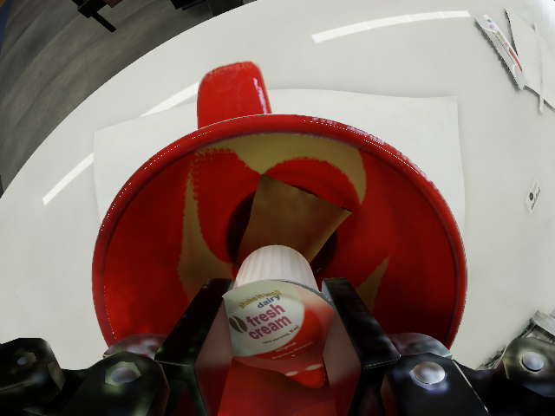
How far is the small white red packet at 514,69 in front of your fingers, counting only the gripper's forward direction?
8.6 cm.

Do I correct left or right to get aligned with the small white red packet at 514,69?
Right.

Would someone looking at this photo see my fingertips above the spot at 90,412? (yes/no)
Yes.

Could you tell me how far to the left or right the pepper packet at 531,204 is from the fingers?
26.3 cm to the right.

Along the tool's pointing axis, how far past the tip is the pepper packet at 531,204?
8.9 cm.

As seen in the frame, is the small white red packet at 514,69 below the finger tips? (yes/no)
No.

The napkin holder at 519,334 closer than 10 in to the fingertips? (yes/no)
No.

